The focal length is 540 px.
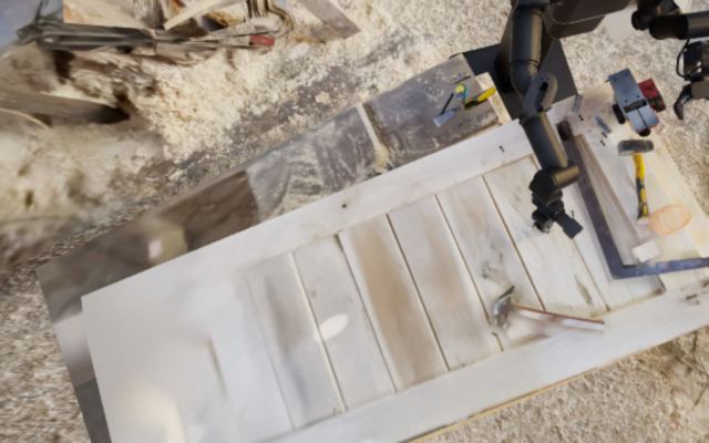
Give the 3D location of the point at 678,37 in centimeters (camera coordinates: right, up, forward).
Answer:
(100.7, 57.3, 166.6)

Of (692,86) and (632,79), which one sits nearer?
(692,86)

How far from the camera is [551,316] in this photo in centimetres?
175.4

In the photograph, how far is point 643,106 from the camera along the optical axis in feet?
5.834

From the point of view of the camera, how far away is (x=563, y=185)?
154.4 centimetres

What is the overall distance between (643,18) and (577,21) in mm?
289

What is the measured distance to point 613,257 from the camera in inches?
70.73

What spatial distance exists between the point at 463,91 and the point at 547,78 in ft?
2.033

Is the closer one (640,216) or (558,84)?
(640,216)

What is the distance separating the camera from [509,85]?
2.576m

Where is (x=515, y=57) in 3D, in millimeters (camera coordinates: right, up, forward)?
(473, 483, 1575)

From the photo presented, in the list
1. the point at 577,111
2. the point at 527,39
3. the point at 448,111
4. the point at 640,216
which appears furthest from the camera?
the point at 448,111

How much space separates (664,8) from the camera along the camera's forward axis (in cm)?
183.7

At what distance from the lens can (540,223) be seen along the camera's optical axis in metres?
1.738

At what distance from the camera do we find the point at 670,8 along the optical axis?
6.021 ft

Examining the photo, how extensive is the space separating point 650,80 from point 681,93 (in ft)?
0.643

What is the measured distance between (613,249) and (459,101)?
80.5cm
